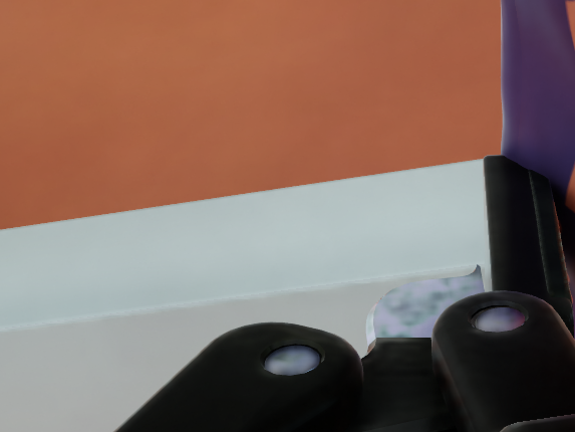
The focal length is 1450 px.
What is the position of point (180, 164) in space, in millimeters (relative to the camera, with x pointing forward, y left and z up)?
(599, 44, 21)

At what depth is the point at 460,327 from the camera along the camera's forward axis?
0.123 meters

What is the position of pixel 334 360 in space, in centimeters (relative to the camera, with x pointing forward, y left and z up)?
(11.9, -0.4, -1.2)

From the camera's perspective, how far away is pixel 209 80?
0.625 metres

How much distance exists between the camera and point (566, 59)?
14.1cm

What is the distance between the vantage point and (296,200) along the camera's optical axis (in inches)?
11.92

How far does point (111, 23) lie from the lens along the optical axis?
665 millimetres

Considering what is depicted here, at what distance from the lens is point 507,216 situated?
5.89 inches

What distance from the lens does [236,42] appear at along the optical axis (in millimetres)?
635

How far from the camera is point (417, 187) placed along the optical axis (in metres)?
0.296

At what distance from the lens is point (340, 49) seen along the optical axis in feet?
2.015
